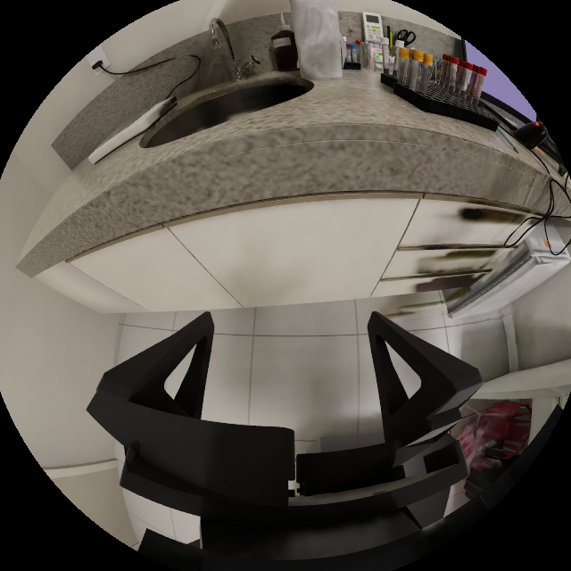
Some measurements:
[request] Straight-line distance, the drawer at (x=404, y=258) to the black tube rack at (x=437, y=105)?
(1) 1406 millimetres
(2) 315 millimetres
(3) 665 millimetres
[reply] (2)
[request] Find the distance between the black tube rack at (x=437, y=105) and the camera.
(1) 155 millimetres
(2) 86 millimetres
[reply] (1)
[request] Which one is more distant from the lens: the orange capped tube at (x=412, y=86) or the drawer at (x=404, y=258)?
(1) the drawer
(2) the orange capped tube
[reply] (1)
[request] Distance, the point at (x=178, y=309) to the orange capped tube at (x=412, y=86)?
(1) 849 millimetres
(2) 350 millimetres
(3) 1322 millimetres
(4) 545 millimetres
[reply] (1)
[request] distance from camera to the point at (x=349, y=475)?
(1) 62 millimetres
(2) 37 millimetres
[reply] (1)
[request] Depth of the point at (x=329, y=430) from the viewer?
(1) 1601 millimetres
(2) 777 millimetres
(3) 1116 millimetres
[reply] (2)
[request] Given the point at (x=146, y=260) and the fridge at (x=509, y=288), return the one farther from the camera.
(1) the point at (x=146, y=260)
(2) the fridge at (x=509, y=288)
[reply] (2)
